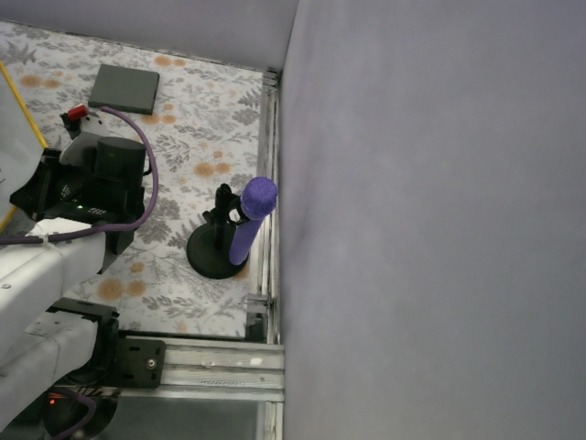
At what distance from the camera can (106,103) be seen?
2.718 ft

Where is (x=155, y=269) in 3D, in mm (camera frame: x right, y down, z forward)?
(-242, 86, 676)

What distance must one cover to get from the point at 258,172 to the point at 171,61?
1.263ft

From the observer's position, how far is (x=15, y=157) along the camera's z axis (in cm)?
57.8

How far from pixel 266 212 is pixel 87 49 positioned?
0.74m

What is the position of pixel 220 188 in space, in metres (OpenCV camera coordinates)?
(-0.105, -0.046, 0.554)

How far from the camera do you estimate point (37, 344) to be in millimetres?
364

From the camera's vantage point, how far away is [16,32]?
901 millimetres

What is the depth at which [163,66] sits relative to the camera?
953mm

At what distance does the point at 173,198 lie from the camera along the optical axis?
29.91 inches

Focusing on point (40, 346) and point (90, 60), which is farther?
point (90, 60)

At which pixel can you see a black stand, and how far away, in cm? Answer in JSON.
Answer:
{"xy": [202, 241], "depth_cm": 70.2}

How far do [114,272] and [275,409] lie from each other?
0.35 metres

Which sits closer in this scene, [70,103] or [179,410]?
[179,410]

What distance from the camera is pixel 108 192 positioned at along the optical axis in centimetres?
45.7

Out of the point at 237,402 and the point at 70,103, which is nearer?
the point at 237,402

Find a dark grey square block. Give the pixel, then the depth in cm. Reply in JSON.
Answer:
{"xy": [128, 89], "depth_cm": 86.4}

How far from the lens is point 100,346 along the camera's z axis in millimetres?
474

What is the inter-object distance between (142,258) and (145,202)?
0.399 ft
